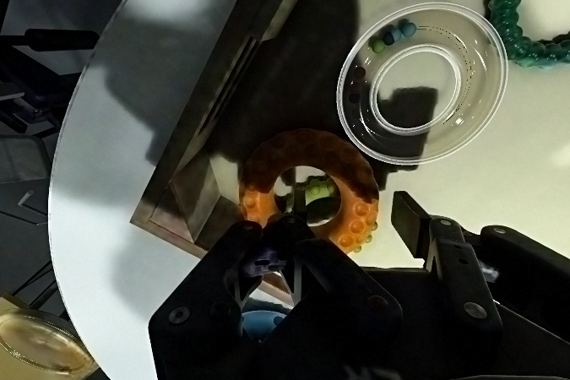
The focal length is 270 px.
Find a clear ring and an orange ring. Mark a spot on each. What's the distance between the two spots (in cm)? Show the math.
Clear ring: at (475, 81), depth ≈ 13.2 cm
Orange ring: at (344, 154), depth ≈ 15.1 cm
Difference across the image ≈ 7.0 cm
Depth difference = 15.1 - 13.2 = 1.9 cm
Distance = sqrt(difference across the image^2 + depth difference^2) = sqrt(7.0^2 + 1.9^2) = 7.3 cm
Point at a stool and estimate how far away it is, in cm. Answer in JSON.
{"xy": [32, 345], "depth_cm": 101.8}
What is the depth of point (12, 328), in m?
0.974
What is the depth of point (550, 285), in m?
0.090
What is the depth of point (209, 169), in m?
0.186
